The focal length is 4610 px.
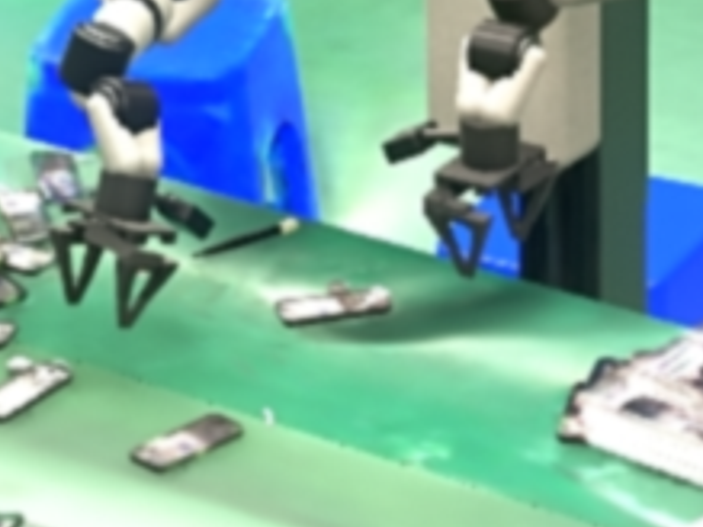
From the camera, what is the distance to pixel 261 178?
5.835 m

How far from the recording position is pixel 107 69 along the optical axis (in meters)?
4.403

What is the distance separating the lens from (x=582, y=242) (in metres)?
4.788

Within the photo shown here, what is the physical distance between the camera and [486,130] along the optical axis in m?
4.257

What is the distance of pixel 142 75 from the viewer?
5.750m

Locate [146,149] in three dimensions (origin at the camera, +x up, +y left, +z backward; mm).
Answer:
(109, 196, -4389)

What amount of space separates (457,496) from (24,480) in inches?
15.88

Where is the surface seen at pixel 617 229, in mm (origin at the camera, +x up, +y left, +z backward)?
(35, -279, -4820)

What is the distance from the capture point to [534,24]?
168.28 inches

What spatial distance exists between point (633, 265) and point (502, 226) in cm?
46.7

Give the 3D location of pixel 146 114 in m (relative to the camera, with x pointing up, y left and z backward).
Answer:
(0.142, 0.196, -4.389)

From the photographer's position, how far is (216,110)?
5.747m

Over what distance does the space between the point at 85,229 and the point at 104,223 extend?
64 mm

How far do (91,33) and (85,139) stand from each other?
1.403 m

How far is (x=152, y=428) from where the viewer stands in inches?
171.48

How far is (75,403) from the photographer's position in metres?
4.406

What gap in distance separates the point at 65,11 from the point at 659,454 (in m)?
1.844
